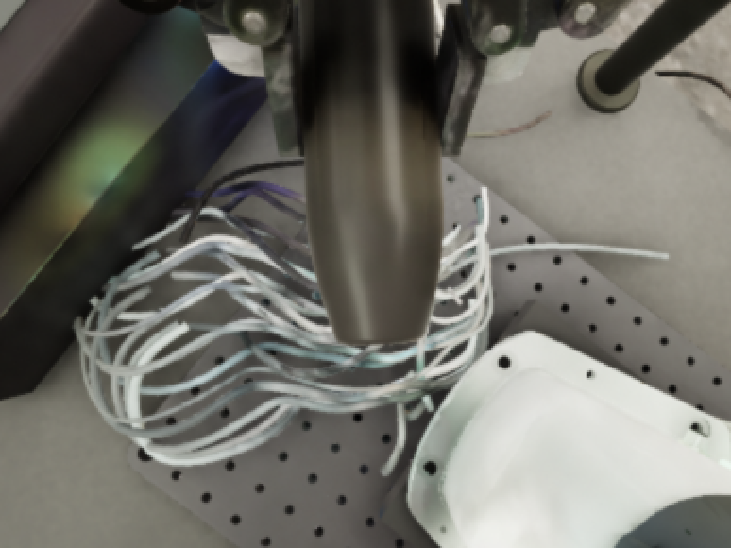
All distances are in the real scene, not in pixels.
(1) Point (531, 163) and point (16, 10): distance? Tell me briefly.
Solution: My estimate is 32.7 cm.
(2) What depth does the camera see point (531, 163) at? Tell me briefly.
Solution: I'd say 39.6 cm.
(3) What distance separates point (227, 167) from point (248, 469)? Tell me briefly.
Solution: ~21.8 cm
